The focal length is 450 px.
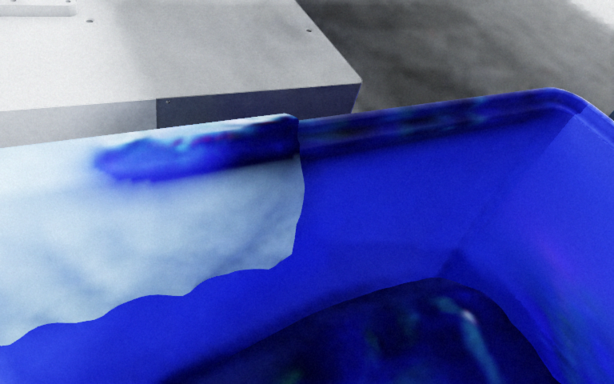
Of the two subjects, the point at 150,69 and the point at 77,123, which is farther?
the point at 150,69

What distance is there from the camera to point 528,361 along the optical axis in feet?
1.69

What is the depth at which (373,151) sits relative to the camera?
16.30 inches

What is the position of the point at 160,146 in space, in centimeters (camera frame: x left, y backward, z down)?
(10.0, -30.5, -3.1)

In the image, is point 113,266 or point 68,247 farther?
point 113,266

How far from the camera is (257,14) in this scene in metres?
0.70

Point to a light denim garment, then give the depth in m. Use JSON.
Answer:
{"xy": [195, 225], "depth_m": 0.338}

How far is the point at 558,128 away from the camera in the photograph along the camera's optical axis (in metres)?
0.53

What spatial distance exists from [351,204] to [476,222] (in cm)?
28.2

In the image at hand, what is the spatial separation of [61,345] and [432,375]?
35.3 centimetres

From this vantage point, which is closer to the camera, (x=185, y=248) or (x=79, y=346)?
(x=185, y=248)

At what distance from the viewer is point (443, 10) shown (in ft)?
5.84

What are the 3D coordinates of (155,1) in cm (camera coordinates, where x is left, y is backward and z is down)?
(22.2, -65.5, -27.9)

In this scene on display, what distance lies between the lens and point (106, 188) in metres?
0.28

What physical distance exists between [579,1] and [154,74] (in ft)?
8.26

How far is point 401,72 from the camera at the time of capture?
4.437 feet

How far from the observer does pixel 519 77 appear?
151.5cm

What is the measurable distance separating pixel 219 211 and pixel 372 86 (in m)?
1.00
